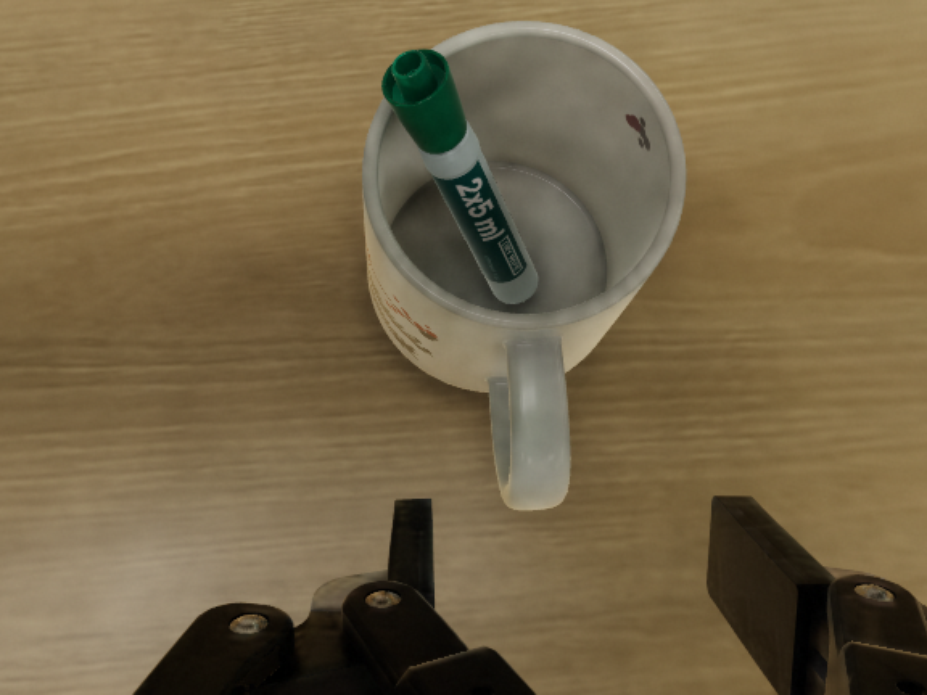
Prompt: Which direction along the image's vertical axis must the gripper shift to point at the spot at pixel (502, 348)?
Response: Up, toward the spot at pixel (502, 348).

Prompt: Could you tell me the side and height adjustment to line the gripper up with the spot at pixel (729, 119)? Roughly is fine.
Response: It needs 10 cm to the right and 9 cm up.

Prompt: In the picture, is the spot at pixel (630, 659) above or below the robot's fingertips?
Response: In the picture, the spot at pixel (630, 659) is below the robot's fingertips.

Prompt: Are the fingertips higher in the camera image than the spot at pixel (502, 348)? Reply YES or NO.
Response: NO.

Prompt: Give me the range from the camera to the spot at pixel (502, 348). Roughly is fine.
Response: It's roughly 23 cm from the lens.

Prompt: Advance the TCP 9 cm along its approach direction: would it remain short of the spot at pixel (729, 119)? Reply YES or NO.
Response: YES.

